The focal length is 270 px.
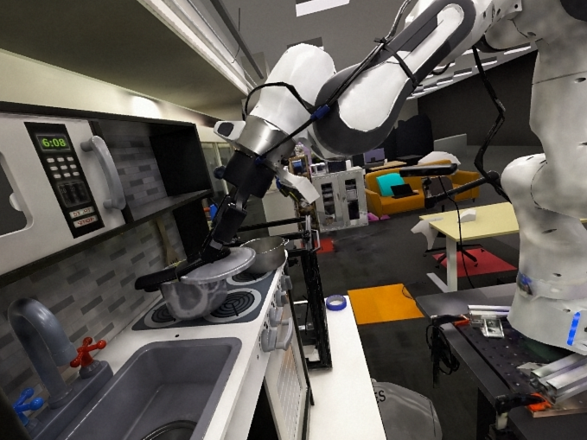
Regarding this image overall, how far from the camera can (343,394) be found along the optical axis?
2.882 feet

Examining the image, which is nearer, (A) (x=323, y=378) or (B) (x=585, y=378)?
(B) (x=585, y=378)

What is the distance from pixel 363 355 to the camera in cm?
102.3

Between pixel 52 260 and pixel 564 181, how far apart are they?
2.528ft

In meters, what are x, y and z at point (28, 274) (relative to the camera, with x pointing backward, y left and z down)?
(-0.262, 0.267, 0.055)

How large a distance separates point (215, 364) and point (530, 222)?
0.69 m

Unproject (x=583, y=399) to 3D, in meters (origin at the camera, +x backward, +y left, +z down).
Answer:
(-0.535, -0.554, 0.346)

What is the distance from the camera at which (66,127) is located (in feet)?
1.09

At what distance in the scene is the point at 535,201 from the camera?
57.3cm

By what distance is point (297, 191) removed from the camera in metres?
0.41

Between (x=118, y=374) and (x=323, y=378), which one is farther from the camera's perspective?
(x=323, y=378)

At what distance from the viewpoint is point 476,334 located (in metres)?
0.73

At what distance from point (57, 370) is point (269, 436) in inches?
14.54

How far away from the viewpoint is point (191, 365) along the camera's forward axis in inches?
17.02

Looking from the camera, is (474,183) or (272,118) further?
(474,183)

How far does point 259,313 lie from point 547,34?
2.178ft

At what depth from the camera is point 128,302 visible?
53.2 centimetres
